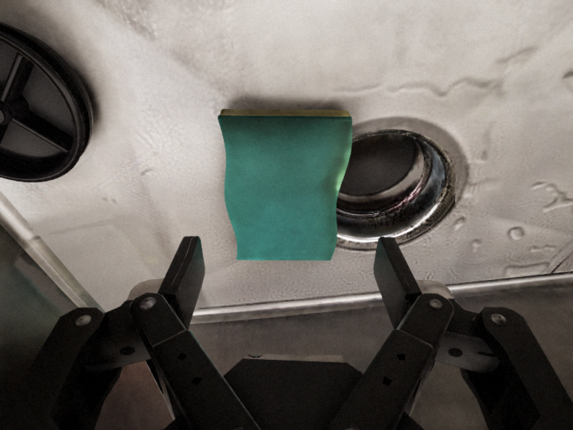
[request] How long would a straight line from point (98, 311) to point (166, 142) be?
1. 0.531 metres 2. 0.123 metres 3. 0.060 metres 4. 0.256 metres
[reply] 2
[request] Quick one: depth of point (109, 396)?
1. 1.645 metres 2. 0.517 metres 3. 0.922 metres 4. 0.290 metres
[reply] 4
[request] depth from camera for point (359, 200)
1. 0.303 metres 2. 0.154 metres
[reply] 1
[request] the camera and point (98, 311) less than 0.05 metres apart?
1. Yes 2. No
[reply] 2
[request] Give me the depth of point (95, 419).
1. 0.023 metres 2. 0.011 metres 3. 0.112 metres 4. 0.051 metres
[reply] 3
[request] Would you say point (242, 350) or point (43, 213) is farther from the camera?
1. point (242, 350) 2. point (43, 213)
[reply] 1
